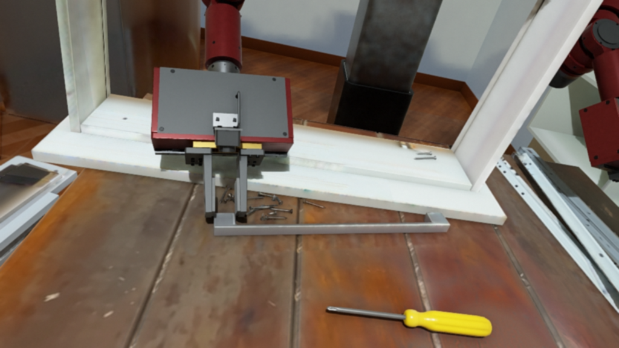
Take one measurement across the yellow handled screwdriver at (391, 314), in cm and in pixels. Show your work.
Actual size ≈ 15.5 cm
Endpoints: (326, 307), (491, 327)
Size in pixels = √((491 − 326)² + (327 − 307)²) = 166 px
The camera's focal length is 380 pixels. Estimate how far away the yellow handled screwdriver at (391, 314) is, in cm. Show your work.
Distance = focal length × actual size / size in pixels = 380 × 15.5 / 166 = 35.5 cm
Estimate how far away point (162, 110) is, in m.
0.40
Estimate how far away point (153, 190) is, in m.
0.44
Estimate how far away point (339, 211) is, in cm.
47.4
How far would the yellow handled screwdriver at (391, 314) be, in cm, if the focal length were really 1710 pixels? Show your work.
Distance = focal length × actual size / size in pixels = 1710 × 15.5 / 166 = 159.7 cm
